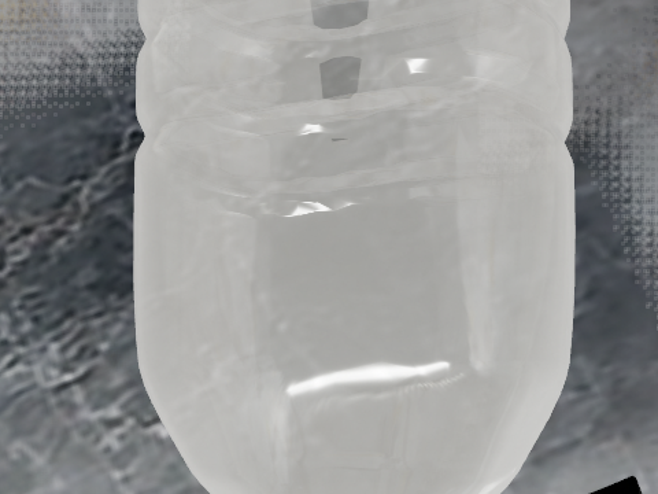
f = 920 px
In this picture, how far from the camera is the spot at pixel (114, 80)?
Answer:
14.1 cm.
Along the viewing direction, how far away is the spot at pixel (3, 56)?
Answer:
14.1 cm.
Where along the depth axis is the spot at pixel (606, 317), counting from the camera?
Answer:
13.7 cm.
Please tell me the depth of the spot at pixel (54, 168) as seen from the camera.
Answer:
13.8 cm.
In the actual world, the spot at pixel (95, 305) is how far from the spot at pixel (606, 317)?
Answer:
7.5 cm.
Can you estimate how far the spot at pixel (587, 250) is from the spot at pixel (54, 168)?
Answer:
8.1 cm.
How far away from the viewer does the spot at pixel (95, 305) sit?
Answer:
13.4 cm.
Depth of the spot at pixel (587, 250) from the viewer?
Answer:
13.8 cm.
